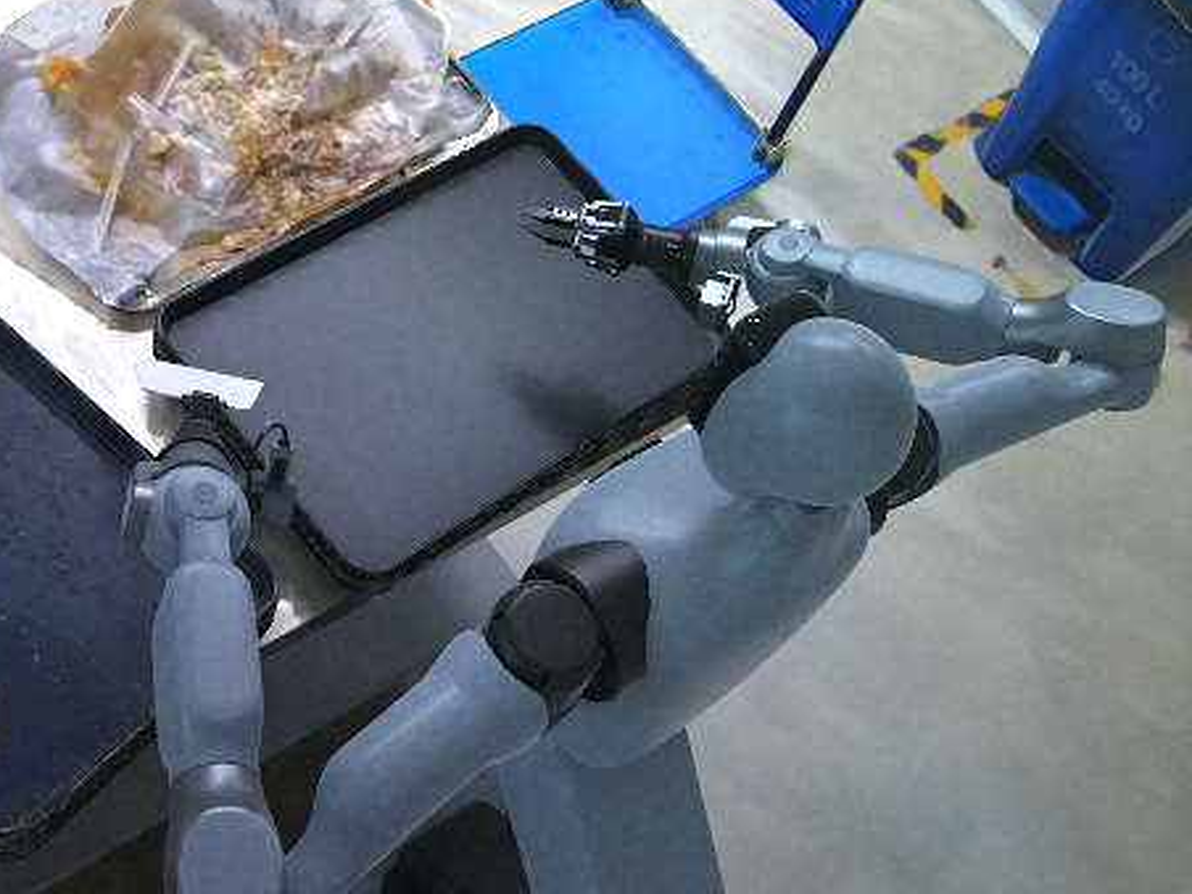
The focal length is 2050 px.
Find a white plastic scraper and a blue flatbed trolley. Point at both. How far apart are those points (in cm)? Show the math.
White plastic scraper: pixel (246, 391), depth ~ 209.3 cm
Blue flatbed trolley: pixel (676, 104), depth ~ 361.0 cm
Difference across the image ~ 75.0 cm
Depth difference = 361.0 - 209.3 = 151.7 cm
Total distance = sqrt(difference across the image**2 + depth difference**2) = sqrt(75.0**2 + 151.7**2) = 169.2 cm
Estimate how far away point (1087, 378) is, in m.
2.07
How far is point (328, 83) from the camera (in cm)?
252.3
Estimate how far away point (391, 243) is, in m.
2.41
